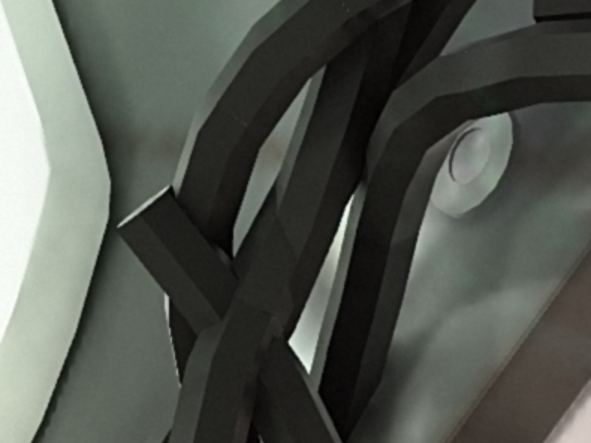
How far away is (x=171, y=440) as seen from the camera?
1.194 ft

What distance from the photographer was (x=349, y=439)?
39.1 cm

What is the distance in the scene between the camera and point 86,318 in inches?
17.18

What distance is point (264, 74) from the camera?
0.358 meters

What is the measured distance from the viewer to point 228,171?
0.366 m

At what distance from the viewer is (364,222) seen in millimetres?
373

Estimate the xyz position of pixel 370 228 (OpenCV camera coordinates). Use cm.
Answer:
(0.7, 0.1, 37.4)

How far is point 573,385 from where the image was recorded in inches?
15.04

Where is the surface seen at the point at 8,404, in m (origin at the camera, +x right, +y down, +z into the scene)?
(-0.033, 0.021, 0.432)

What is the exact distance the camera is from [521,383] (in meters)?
0.379

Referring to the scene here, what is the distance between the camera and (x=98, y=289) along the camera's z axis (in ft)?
1.432
